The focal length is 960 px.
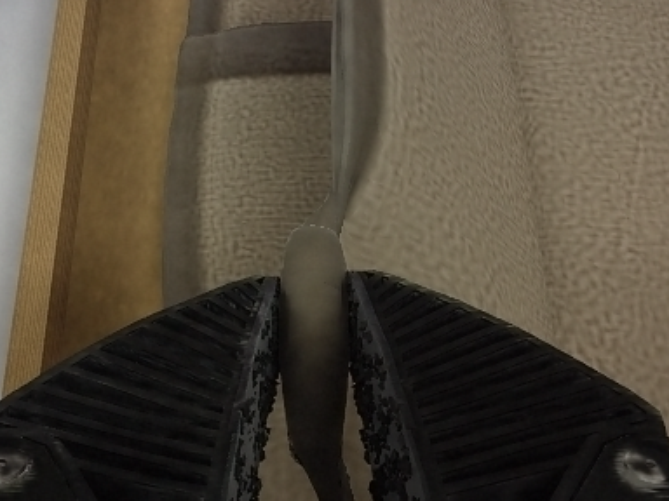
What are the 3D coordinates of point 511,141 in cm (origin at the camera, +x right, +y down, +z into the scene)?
(4.2, -2.6, 22.9)

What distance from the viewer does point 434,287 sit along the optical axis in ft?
0.585

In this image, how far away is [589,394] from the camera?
0.108 meters

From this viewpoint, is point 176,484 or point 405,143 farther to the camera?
point 405,143

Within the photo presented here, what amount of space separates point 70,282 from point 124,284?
0.014m

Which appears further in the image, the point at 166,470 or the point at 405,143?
the point at 405,143

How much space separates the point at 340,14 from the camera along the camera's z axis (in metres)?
0.184

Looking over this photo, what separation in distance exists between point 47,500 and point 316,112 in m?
0.181

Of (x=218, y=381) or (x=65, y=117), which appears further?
(x=65, y=117)

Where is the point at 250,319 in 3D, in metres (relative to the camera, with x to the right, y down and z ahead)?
(-0.011, 0.009, 0.124)

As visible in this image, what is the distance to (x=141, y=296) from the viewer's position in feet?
0.804

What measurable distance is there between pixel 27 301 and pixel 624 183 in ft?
0.480

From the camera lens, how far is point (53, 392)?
10.6 cm

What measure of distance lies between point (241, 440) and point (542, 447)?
31 millimetres

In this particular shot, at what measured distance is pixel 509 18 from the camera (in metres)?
0.260

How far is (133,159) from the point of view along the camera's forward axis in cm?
26.5

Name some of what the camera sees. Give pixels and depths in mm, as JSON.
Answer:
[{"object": "wooden tray wall", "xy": [68, 79], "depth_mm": 256}]

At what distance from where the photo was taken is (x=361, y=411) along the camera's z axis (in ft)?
0.437
